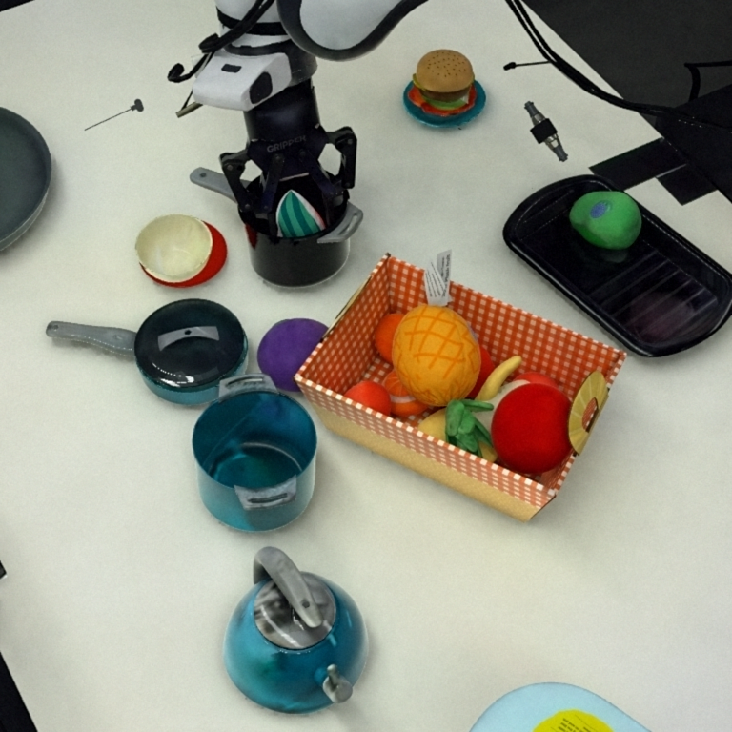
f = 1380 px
- What depth would a depth sensor at the camera report for the red plush toy at (518, 423)?
- 1.23 meters
- Camera-to-teal kettle at (284, 675) range?
- 1.15 meters
- Give me the depth of the teal pot at (245, 482).
- 1.32 meters
- Which is nearer to the camera, would you say: the orange plush toy at (430, 354) or the green plush toy at (601, 212)?
- the orange plush toy
- What depth would a depth sensor at the camera report for the watermelon plush toy at (288, 221)?
- 1.39 meters
- hey which is further back, pixel (205, 53) or pixel (682, 3)
- pixel (682, 3)
- Check which of pixel (213, 219) and pixel (437, 689) is farther from the camera.
- pixel (213, 219)
